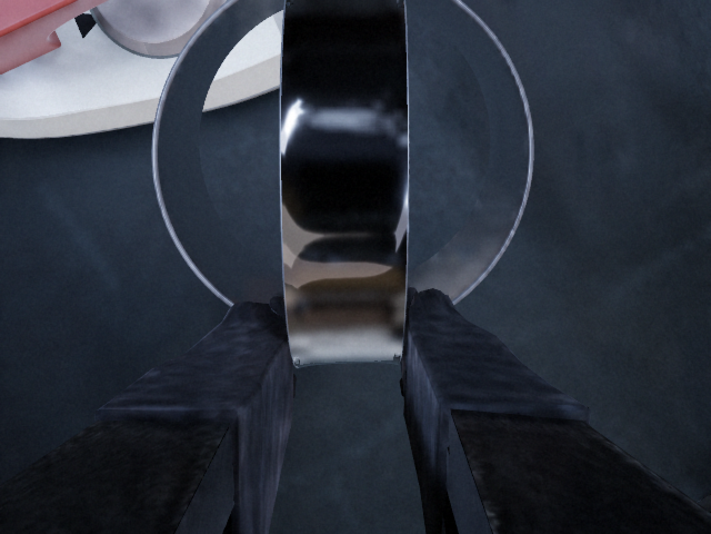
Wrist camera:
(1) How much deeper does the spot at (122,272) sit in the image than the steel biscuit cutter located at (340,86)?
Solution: 212 millimetres.
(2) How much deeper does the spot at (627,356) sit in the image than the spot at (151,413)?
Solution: 223 millimetres.
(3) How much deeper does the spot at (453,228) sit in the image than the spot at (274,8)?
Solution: 148 millimetres.
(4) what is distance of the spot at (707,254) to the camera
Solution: 291 millimetres.
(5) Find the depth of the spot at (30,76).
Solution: 255 millimetres.
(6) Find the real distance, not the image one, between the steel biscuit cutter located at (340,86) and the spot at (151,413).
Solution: 36 millimetres.
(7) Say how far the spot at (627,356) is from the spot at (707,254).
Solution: 45 millimetres.
